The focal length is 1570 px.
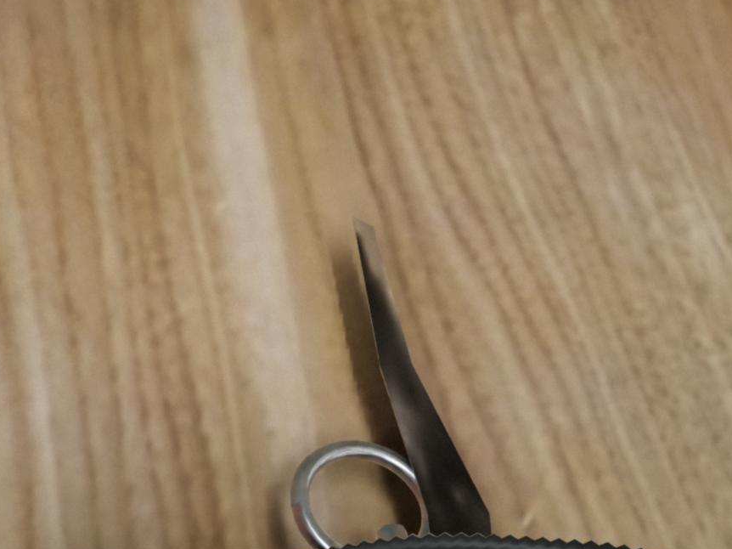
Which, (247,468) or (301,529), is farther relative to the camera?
(247,468)

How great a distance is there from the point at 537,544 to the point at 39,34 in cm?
25.5

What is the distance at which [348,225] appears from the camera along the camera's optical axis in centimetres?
37.1

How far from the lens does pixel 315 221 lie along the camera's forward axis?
372mm

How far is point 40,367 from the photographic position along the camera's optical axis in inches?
13.85

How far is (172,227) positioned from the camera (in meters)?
0.372

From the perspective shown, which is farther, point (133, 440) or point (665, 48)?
point (665, 48)

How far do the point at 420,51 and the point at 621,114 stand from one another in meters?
0.053

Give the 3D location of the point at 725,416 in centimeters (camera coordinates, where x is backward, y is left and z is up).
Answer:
(-34.1, -7.8, -3.1)

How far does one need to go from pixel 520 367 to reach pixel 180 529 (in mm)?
83

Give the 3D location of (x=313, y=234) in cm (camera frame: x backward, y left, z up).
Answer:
(-37.0, 1.2, 1.0)

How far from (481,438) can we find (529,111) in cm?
9.1

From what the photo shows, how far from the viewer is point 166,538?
329mm

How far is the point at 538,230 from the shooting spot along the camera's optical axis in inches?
14.51

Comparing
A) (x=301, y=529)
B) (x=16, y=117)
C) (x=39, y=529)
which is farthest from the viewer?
(x=16, y=117)

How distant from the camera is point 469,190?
37.5cm

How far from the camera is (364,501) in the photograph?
0.332 m

